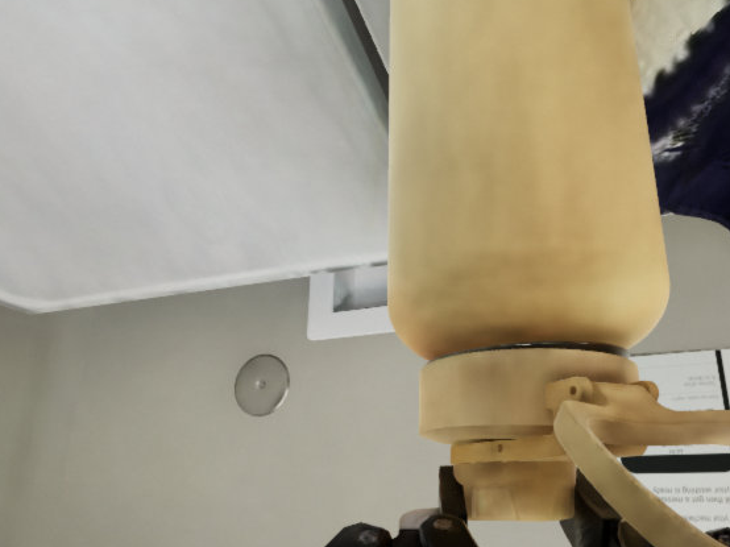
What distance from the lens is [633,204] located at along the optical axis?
0.407 feet

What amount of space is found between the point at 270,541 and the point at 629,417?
723mm

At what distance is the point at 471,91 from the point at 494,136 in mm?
18

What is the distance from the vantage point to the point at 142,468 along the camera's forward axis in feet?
2.733

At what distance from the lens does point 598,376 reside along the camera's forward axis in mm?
112

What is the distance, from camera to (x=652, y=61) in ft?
0.725

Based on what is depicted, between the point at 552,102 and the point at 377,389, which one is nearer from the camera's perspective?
the point at 552,102

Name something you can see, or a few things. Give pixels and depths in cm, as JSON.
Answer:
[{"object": "pale yellow bottle", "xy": [488, 9], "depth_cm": 15.1}]

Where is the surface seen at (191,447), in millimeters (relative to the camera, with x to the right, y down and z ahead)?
(-284, 304, 807)

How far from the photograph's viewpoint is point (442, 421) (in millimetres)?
125

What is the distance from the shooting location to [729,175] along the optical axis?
0.772ft

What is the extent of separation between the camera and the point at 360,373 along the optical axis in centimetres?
72.8

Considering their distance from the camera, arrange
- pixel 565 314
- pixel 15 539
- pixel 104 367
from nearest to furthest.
pixel 565 314 → pixel 15 539 → pixel 104 367

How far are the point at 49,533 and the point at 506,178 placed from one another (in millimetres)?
1059

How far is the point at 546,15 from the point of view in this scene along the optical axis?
5.71 inches

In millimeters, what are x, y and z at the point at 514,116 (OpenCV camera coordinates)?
(42, -40, 133)

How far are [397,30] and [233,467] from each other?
732 millimetres

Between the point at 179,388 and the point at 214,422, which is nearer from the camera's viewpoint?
the point at 214,422
